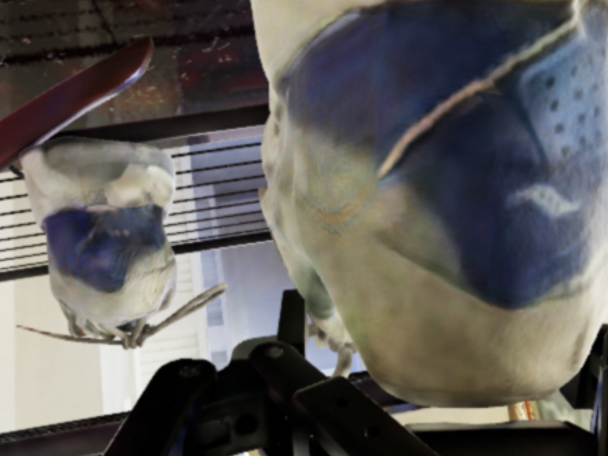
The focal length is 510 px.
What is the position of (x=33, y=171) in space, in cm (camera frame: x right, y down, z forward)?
(-14.9, -3.1, 27.9)

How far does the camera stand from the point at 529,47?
7.5cm

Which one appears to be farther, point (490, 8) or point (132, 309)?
point (132, 309)

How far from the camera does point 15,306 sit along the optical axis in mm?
1281

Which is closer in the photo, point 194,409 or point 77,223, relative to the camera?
point 194,409

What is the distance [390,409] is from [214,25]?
339mm

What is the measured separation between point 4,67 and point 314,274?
434 millimetres

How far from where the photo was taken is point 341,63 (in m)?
0.098

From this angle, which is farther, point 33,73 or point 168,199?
point 33,73

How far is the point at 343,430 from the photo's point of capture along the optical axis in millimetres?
84

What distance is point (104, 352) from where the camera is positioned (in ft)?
4.223

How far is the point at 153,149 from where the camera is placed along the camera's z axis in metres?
0.297

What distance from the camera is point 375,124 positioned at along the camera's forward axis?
8.5cm

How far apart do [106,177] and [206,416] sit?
0.200m

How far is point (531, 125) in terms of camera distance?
0.249ft

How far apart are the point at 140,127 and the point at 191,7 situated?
0.159 m

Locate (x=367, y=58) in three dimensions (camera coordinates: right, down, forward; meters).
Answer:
(0.011, -0.030, 0.092)
